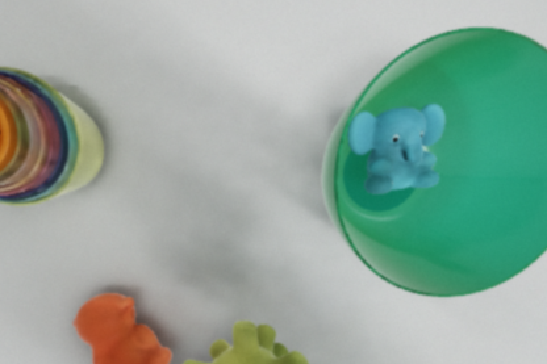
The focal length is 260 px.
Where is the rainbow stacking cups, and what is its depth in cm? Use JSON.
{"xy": [88, 137], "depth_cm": 18.3}
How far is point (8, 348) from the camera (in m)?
0.24
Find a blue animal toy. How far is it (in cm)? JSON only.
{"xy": [393, 142], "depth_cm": 19.1}
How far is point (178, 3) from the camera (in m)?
0.20
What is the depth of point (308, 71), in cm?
21.3
